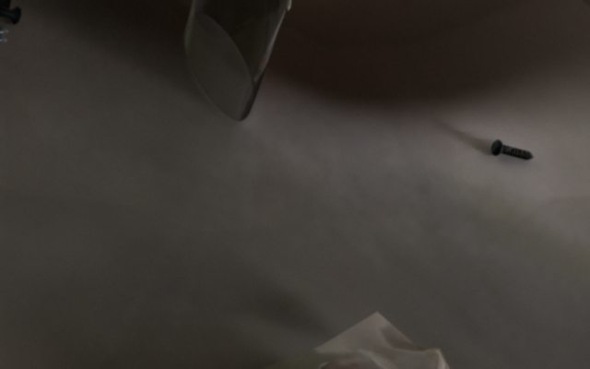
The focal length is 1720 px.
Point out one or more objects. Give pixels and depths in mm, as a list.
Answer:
- clear plastic bag [233,84]: 639 mm
- dark screw [498,146]: 702 mm

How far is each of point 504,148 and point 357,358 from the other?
0.183 metres

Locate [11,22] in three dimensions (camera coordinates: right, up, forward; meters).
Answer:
(-0.104, 0.060, 0.633)

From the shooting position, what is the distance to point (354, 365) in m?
0.540

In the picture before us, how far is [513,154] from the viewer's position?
70.6cm

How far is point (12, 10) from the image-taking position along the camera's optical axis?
0.629 meters

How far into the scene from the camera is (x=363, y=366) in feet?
1.780

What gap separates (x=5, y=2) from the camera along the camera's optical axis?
0.634 meters

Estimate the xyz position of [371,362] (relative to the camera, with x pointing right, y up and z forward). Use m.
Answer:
(0.025, -0.057, 0.550)

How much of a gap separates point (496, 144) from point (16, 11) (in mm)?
204

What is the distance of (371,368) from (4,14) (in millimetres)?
196

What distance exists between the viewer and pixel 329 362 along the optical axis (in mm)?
537

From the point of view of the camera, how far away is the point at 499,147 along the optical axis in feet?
2.303

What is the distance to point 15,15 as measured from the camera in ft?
2.064
